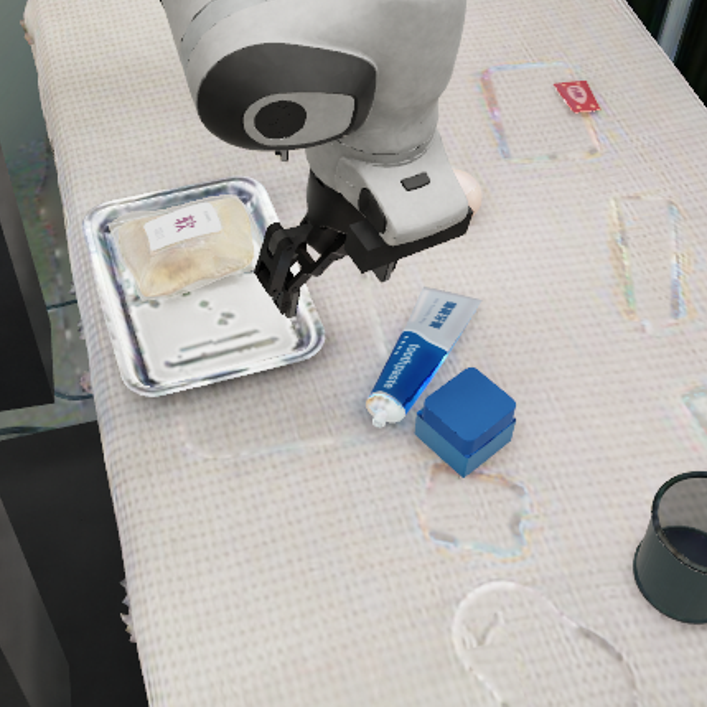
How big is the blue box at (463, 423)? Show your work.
Actual size ≈ 8.0 cm
Edges: (435, 452), (500, 387)
Size in pixels = √((500 - 435)² + (452 - 387)²) = 92 px
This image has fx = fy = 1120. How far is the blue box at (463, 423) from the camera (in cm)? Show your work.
Distance from the camera = focal length · actual size / size in pixels = 1120 · 8.0 / 92 = 97.4 cm
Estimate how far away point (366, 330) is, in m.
1.06
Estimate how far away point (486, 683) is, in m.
0.83
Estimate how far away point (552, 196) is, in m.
1.18
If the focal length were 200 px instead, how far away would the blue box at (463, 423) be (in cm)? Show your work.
Distance from the camera = focal length · actual size / size in pixels = 200 · 8.0 / 92 = 17.4 cm
